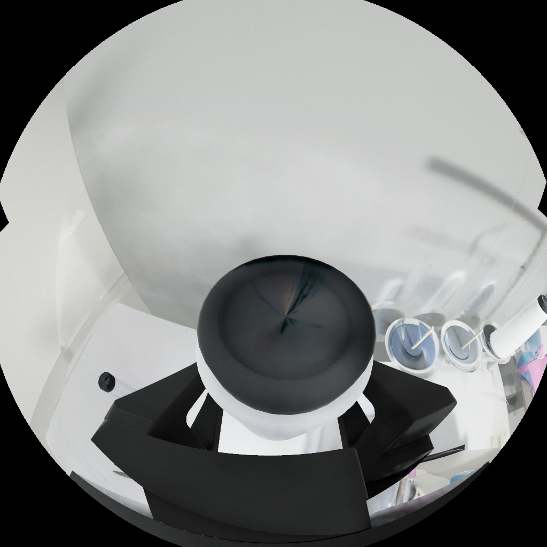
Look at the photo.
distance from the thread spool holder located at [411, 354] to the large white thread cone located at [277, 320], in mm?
Roughly 361 millimeters
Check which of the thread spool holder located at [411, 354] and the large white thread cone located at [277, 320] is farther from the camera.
The thread spool holder
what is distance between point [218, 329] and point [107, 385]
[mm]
Roughly 355 millimeters
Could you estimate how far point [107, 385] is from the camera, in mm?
Roughly 208 millimeters
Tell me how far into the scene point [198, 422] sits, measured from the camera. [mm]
Roughly 75 millimeters
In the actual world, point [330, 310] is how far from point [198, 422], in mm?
Roughly 89 millimeters
